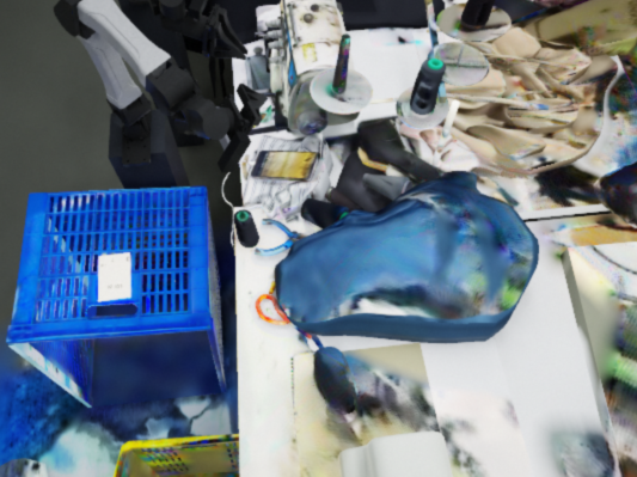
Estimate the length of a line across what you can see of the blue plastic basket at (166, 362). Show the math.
Actual size ≈ 49.7 cm
Edge pixels: (14, 302), (219, 293)
Apparent size = √((219 - 14)² + (302 - 293)²) = 205 px
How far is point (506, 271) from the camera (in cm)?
115.3
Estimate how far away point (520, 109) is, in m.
1.36
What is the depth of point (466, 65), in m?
1.21
